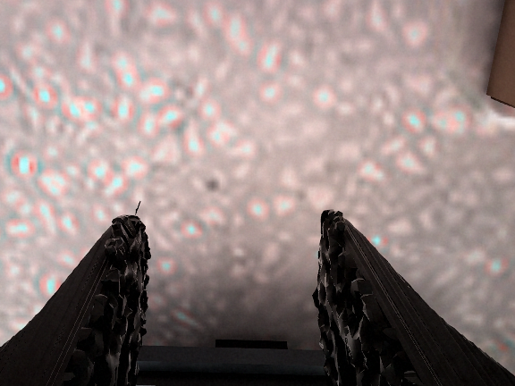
[request] Say whether the surface at column 148, row 295 is left of the gripper. Return JSON.
[reply] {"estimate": true}
[request] Work out how far the surface at column 148, row 295 is from the camera's viewpoint. Give it in inches. Return JSON.
[reply] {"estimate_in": 11.8}
